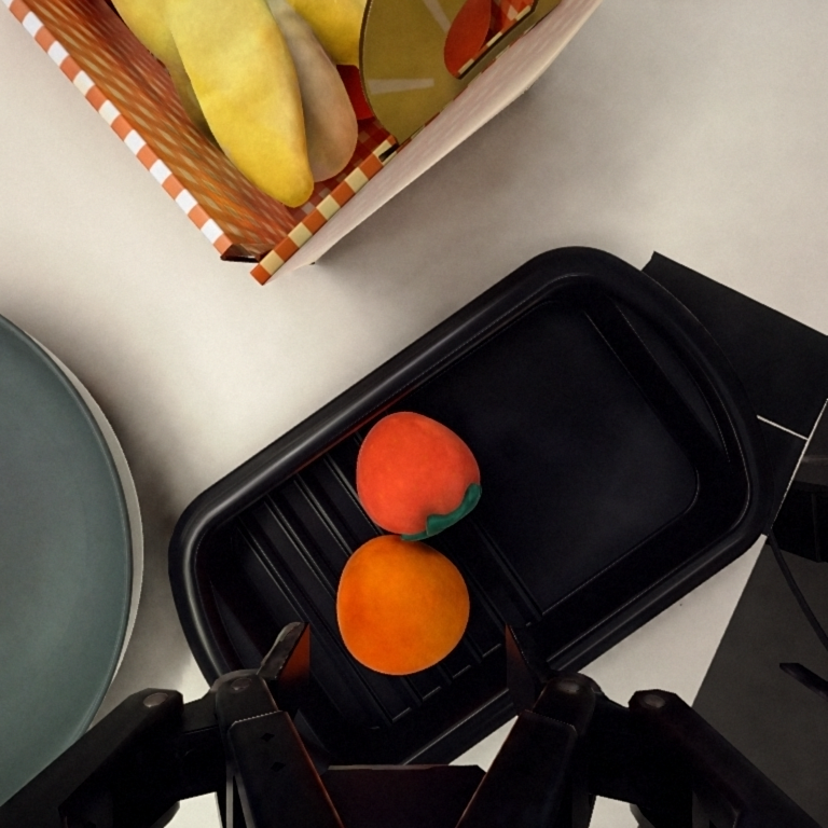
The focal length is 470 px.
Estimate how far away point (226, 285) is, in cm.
22.6
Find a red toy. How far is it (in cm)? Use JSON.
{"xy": [405, 499], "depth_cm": 17.1}
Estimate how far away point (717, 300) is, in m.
0.225
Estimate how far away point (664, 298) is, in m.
0.195
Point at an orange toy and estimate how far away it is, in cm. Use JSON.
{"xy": [382, 583], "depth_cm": 17.9}
